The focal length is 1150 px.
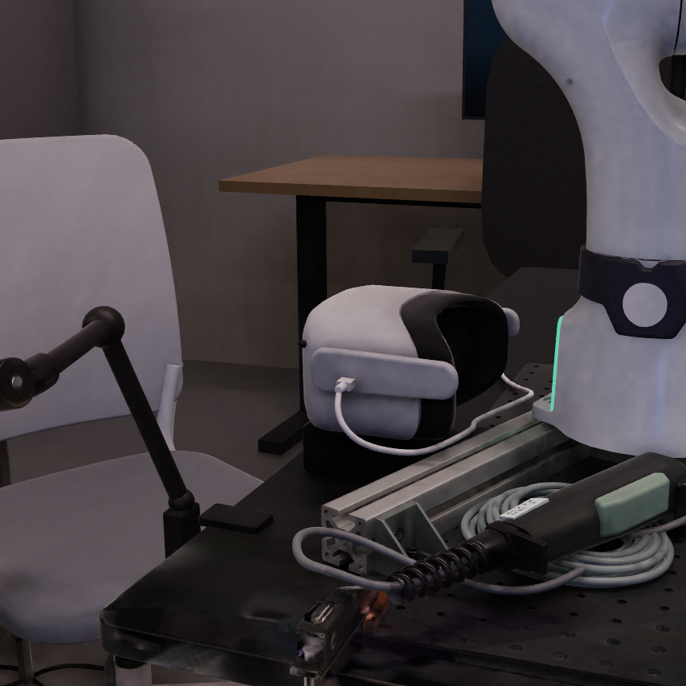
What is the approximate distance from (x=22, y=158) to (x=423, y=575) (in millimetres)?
1278

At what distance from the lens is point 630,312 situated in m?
0.82

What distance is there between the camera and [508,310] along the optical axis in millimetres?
983

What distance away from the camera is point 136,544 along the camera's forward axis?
1483 mm

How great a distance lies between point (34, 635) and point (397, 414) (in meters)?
0.67

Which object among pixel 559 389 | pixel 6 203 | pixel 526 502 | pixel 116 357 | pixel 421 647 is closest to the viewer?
pixel 421 647

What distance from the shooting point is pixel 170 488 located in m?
0.85

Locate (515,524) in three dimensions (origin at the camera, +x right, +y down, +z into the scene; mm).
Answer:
(106, 111, 710)

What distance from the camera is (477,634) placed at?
0.67 m

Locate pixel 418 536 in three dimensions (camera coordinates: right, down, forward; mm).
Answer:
(50, 129, 773)

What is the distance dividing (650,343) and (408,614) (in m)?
0.27

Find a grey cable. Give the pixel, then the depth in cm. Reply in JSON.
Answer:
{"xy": [389, 587], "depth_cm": 64.8}

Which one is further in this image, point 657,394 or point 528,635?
point 657,394

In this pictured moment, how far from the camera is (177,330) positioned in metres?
1.83

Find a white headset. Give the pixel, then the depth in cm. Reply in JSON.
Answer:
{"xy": [409, 368], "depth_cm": 82.4}

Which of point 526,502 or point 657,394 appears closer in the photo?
point 526,502

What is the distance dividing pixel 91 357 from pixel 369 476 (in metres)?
0.97

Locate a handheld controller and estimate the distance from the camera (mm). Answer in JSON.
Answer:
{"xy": [666, 488], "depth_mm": 766}

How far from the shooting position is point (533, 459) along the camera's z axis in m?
0.91

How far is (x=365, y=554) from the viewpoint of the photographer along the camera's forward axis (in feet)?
2.45
